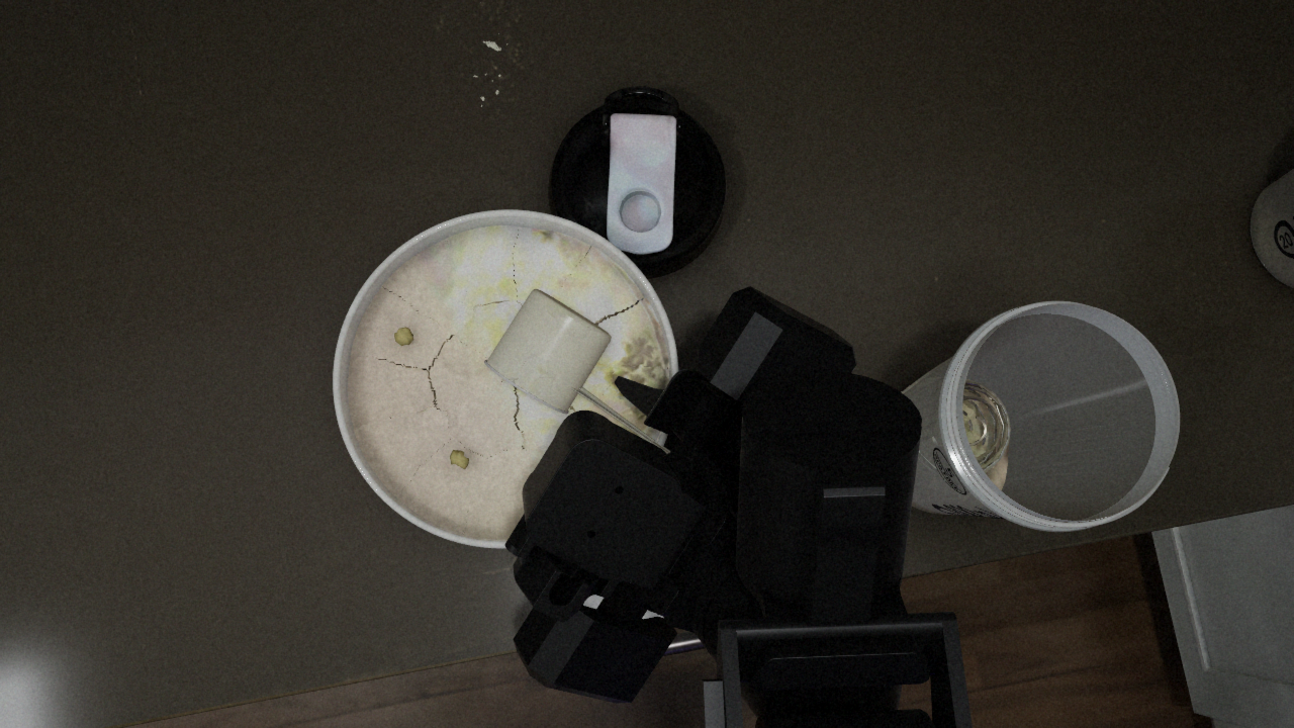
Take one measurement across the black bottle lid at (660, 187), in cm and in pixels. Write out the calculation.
Physical size: about 9.5 cm
Edge pixels: (571, 128), (719, 227)
Apparent size = sqrt((719 - 571)^2 + (227 - 128)^2) = 178 px
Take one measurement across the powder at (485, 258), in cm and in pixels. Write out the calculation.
Physical size: about 3.8 cm
Edge pixels: (480, 227), (494, 303)
Apparent size = sqrt((494 - 480)^2 + (303 - 227)^2) = 77 px
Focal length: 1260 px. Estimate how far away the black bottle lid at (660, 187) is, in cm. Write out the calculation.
Depth = focal length * physical size / apparent size = 1260 * 9.5 / 178 = 67.2 cm
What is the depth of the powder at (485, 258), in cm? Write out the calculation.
Depth = focal length * physical size / apparent size = 1260 * 3.8 / 77 = 62.2 cm
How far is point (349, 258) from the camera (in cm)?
67.8
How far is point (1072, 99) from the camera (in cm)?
71.2
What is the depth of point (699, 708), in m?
1.562
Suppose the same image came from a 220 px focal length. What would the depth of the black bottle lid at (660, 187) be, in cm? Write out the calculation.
Depth = focal length * physical size / apparent size = 220 * 9.5 / 178 = 11.7 cm
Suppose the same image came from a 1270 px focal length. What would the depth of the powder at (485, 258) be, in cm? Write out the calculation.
Depth = focal length * physical size / apparent size = 1270 * 3.8 / 77 = 62.7 cm
